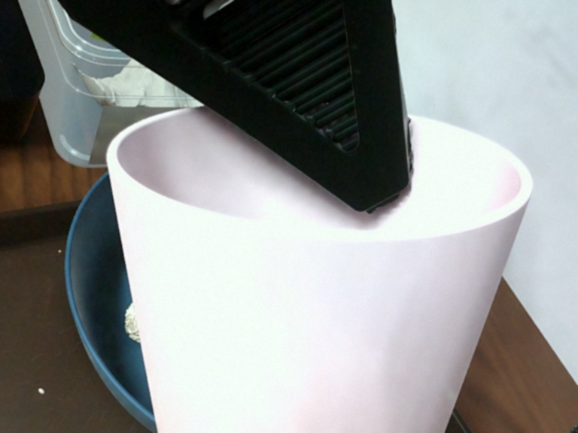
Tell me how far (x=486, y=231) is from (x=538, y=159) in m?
0.405

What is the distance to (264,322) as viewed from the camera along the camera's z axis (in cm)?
8.9

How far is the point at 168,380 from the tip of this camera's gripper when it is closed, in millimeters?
23

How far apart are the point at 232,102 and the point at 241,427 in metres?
0.066

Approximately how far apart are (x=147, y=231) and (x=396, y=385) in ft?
0.148

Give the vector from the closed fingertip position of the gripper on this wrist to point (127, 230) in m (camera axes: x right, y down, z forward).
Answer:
(-0.023, -0.035, 0.004)

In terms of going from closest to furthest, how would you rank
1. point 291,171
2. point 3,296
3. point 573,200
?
point 291,171 < point 3,296 < point 573,200

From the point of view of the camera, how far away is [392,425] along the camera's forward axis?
0.102 m

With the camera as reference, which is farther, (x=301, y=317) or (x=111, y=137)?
(x=111, y=137)

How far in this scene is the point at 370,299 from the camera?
0.284ft

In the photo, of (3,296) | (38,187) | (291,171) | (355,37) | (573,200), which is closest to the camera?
(355,37)

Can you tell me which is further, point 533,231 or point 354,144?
point 533,231

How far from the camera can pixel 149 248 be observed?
9.5 centimetres

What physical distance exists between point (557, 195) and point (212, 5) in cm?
36.3

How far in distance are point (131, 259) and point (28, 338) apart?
239 millimetres

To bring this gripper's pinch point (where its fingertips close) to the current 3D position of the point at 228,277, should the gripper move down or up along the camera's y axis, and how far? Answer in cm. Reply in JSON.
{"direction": "up", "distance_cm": 2.9}

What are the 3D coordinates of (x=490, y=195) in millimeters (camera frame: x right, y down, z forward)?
(40, -4, 123)

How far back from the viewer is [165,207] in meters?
0.088

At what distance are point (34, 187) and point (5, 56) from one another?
10.8 centimetres

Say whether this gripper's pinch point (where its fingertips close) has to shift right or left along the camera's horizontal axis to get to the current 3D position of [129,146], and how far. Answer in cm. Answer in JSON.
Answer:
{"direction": "left", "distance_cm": 2.7}

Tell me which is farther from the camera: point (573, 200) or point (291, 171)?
point (573, 200)

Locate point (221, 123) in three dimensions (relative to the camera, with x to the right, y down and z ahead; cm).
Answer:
(-1.6, -2.1, 14.3)

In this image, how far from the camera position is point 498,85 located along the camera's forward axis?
483 mm

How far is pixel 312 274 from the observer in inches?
3.30

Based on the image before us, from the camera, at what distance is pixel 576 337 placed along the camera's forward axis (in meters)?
0.448

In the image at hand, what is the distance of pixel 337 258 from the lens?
8.3 cm

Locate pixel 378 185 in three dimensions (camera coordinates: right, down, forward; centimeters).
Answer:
(2.1, -0.7, 14.2)
